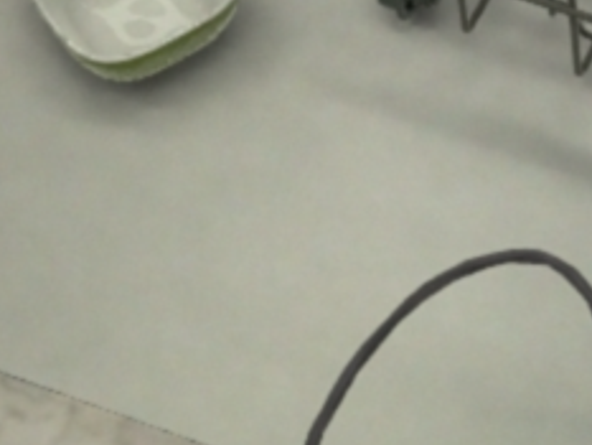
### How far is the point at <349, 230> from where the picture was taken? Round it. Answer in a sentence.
It's roughly 1.9 m from the lens.

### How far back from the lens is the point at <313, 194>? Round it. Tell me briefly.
1.9 m or so.

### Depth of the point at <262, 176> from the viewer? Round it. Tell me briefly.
Estimated at 1.9 m.

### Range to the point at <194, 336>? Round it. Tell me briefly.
About 1.9 m from the camera.

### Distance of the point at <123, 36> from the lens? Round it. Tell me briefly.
Somewhere near 2.0 m.

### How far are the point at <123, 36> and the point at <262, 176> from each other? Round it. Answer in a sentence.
My estimate is 0.1 m.

